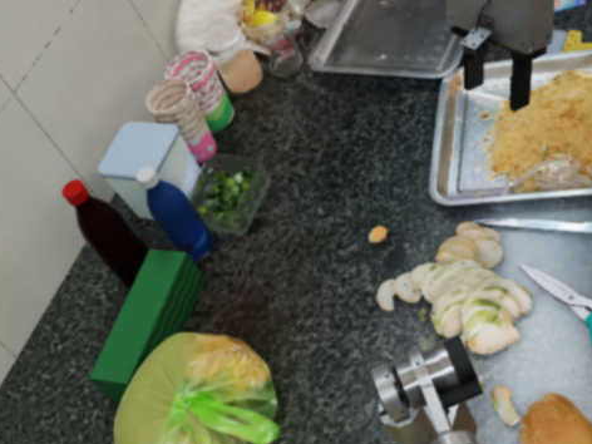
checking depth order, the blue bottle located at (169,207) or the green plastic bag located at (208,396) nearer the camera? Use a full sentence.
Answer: Of the blue bottle located at (169,207) and the green plastic bag located at (208,396), the camera is closer to the green plastic bag.
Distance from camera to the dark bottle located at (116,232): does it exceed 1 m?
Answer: yes
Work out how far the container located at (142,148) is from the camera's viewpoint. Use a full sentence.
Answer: From the viewpoint of this photo, the container located at (142,148) is 1.64 m away.
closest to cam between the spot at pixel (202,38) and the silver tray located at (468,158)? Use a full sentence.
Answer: Comparing the spot at pixel (202,38) and the silver tray located at (468,158), the smaller distance from the camera belongs to the silver tray located at (468,158).
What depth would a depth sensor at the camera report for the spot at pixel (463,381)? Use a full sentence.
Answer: The depth of the spot at pixel (463,381) is 0.96 m.
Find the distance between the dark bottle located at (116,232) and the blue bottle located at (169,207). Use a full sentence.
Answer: The distance of the dark bottle located at (116,232) from the blue bottle located at (169,207) is about 0.09 m.
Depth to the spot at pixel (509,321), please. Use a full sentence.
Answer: The range from the camera to the spot at pixel (509,321) is 1.36 m.
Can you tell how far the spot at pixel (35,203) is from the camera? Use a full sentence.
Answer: In camera coordinates, the spot at pixel (35,203) has a depth of 1.64 m.
